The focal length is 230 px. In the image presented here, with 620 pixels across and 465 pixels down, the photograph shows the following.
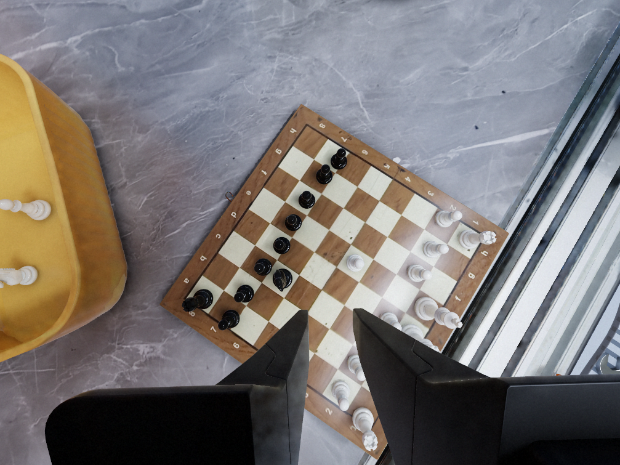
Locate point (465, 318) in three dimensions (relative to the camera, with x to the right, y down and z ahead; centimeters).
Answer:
(17.0, 9.5, 25.5)

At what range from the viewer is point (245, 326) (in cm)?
21.4

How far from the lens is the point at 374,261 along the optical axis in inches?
8.65

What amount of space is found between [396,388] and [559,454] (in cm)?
3.5

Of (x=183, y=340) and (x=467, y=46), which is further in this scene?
(x=467, y=46)

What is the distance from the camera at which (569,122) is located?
0.880 ft

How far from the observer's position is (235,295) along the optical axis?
193 mm

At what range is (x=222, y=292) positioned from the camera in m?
0.217

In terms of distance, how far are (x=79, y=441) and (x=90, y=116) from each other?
336 millimetres

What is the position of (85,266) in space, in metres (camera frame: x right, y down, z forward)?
(-0.170, 0.026, 0.173)

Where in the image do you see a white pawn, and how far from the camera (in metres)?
(415, 273), 0.209 metres

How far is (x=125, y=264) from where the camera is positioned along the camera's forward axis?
0.225m

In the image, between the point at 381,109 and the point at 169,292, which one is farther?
the point at 381,109

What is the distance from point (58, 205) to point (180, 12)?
0.249 metres

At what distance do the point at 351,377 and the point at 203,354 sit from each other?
143 millimetres

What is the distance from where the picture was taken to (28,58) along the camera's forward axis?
254 mm

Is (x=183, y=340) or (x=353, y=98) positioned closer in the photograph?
(x=183, y=340)

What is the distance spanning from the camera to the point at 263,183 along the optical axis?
227mm
